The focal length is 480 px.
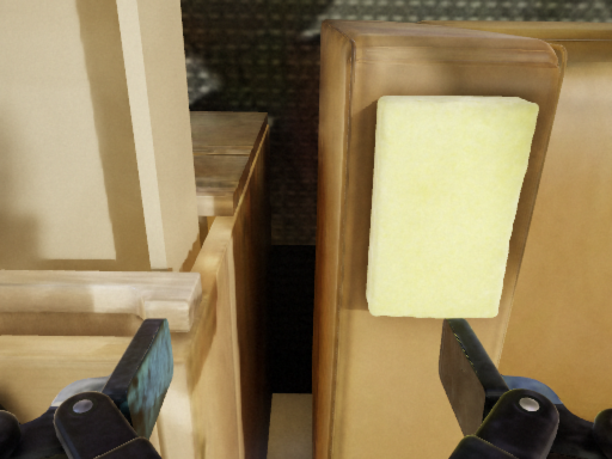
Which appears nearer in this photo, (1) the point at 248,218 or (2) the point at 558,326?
(1) the point at 248,218

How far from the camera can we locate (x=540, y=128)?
9.29 inches

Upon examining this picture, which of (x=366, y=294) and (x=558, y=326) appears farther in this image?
(x=558, y=326)

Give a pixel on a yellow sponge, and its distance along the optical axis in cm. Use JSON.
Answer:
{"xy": [453, 252], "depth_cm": 24.0}

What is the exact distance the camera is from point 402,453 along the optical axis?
1.068ft

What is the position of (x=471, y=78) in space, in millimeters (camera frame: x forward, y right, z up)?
(226, 78, 71)

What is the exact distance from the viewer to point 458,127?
0.214m

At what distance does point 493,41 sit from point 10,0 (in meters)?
0.333

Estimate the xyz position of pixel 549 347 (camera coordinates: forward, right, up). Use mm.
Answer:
(578, 293, -142)

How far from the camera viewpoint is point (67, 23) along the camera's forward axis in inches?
13.88

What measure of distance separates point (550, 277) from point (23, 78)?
1.788 ft

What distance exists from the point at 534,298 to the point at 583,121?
0.661ft

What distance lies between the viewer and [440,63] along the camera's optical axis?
227 mm

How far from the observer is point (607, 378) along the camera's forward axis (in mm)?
595

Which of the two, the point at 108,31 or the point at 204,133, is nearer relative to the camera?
the point at 108,31

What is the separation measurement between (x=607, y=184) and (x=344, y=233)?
366 mm

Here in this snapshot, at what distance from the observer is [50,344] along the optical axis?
0.846 ft

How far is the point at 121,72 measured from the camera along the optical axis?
1.201 ft
